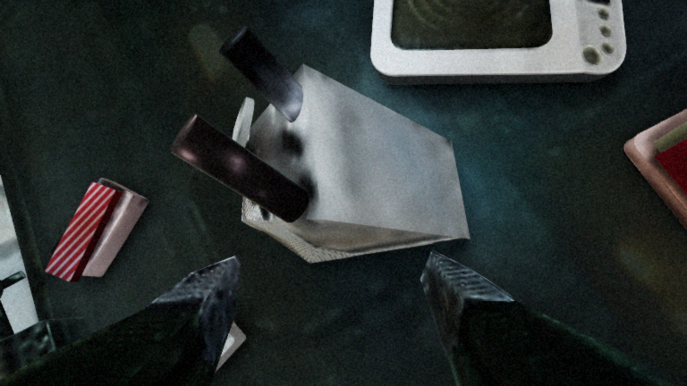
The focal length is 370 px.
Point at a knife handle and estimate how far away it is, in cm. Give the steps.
Pixel: (267, 184)
Edge pixels: (179, 131), (305, 208)
Size in the image = √((305 − 179)² + (208 − 131)²) = 148 px
Physical size ≈ 5.5 cm
Depth = focal length × physical size / size in the image = 370 × 5.5 / 148 = 13.8 cm
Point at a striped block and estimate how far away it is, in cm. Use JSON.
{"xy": [113, 226], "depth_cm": 28.0}
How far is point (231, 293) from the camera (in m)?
0.104
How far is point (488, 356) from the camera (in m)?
0.079
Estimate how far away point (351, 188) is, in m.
0.165
